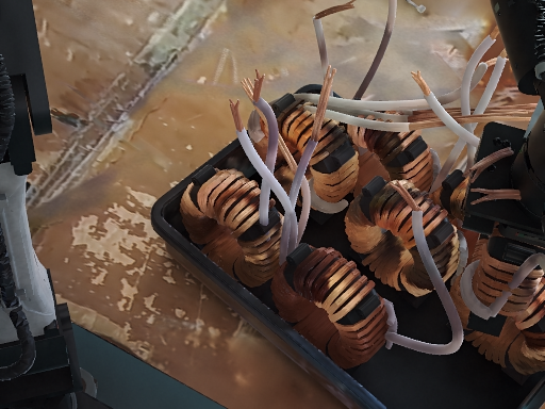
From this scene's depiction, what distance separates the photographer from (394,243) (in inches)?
39.64

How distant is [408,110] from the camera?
100.1 centimetres

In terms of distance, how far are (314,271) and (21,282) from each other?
0.844 feet

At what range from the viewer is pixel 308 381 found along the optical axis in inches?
38.04

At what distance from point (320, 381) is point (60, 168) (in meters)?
0.34

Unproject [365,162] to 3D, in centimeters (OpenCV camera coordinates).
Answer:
(9.1, -4.1, 105.3)

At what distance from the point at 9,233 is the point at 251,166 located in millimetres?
409

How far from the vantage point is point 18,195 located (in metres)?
0.67

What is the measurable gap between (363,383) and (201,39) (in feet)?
1.43

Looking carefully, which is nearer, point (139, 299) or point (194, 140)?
point (139, 299)

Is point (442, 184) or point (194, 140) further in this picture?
point (194, 140)

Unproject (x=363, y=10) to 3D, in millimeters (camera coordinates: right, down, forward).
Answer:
(104, -222, 1232)

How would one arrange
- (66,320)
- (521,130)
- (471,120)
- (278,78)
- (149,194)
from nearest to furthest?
1. (521,130)
2. (66,320)
3. (471,120)
4. (149,194)
5. (278,78)

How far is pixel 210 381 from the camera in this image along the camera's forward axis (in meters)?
0.96

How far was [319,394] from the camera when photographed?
37.81 inches

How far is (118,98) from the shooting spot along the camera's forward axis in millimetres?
1126

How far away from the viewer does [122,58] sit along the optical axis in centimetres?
115.8
